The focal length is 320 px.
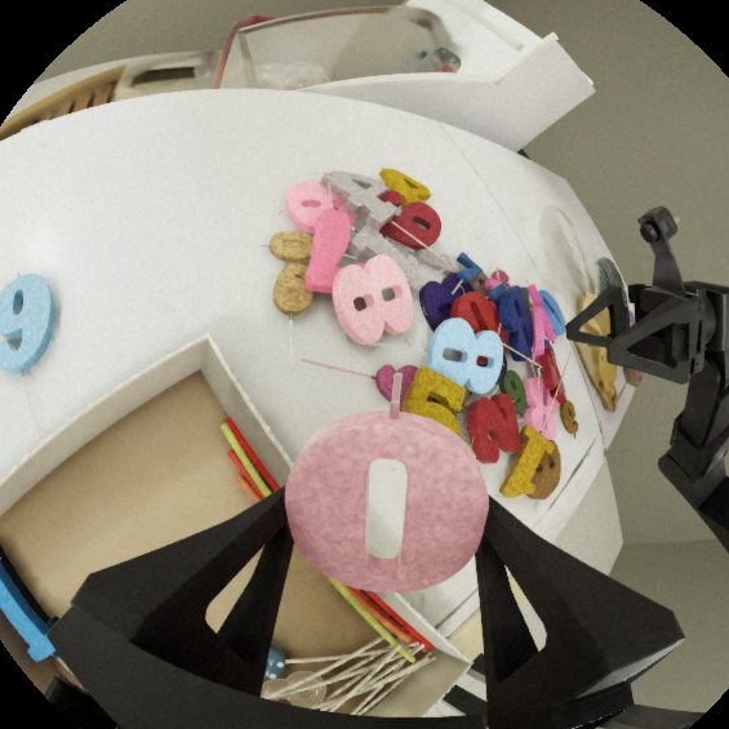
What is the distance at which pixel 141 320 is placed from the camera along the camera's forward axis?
0.584 feet

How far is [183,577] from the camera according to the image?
4.3 cm

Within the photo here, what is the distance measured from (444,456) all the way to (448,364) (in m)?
0.187

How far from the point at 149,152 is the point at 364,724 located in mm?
375

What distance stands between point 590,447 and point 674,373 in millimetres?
268

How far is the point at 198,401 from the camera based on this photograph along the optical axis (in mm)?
180

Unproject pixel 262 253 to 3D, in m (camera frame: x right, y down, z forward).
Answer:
(-0.081, -0.088, 0.234)

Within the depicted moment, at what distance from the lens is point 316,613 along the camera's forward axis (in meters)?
0.166

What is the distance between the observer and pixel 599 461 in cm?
39.2

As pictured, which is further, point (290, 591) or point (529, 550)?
point (290, 591)

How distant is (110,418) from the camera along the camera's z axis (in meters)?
0.141

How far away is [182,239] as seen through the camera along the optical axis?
207mm

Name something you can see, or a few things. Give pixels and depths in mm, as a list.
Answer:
- clear plastic bag (555, 231): 523 mm
- light blue number candle (35, 325): 129 mm
- small green number (511, 377): 311 mm
- pale pink number candle (452, 480): 81 mm

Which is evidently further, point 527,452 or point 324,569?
point 527,452

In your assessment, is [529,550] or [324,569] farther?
[324,569]

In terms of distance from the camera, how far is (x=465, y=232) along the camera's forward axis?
1.219 feet

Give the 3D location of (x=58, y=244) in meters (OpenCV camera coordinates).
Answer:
(-0.241, -0.098, 0.155)

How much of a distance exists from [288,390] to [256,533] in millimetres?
145
